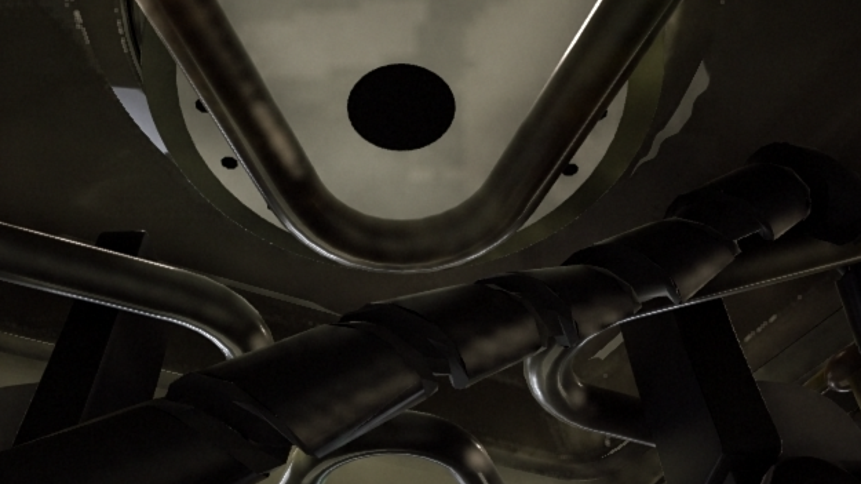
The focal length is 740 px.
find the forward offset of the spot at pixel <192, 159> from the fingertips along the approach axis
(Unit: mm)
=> 11 millimetres
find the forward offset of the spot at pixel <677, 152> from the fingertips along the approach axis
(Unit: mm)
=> 36 millimetres
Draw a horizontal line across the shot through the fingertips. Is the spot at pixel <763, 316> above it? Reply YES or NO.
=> NO
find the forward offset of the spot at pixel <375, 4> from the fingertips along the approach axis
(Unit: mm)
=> 10 millimetres
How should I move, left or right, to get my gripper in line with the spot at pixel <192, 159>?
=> left
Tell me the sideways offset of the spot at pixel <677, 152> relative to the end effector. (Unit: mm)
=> right 62 millimetres
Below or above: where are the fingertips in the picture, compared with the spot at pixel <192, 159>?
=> below
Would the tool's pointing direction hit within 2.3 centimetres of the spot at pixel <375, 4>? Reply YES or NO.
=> NO
